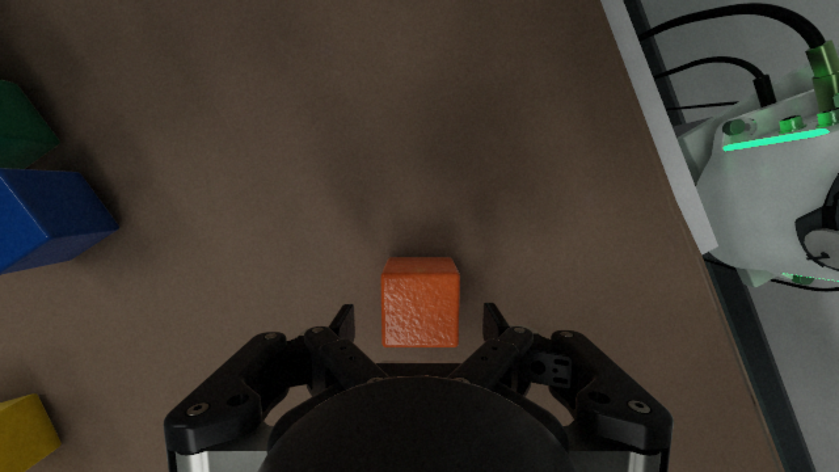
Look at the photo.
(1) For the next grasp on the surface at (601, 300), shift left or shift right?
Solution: right
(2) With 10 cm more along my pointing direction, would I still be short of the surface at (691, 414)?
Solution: no
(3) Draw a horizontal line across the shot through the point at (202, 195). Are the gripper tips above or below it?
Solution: below
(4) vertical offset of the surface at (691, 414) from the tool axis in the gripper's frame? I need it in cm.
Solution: 10.6 cm down
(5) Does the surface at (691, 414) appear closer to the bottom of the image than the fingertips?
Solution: yes
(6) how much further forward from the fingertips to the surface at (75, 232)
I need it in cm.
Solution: 1.8 cm
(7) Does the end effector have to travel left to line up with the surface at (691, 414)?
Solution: no
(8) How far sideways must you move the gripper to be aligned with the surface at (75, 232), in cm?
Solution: 22.1 cm left
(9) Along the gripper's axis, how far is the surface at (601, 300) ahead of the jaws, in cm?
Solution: 5.3 cm
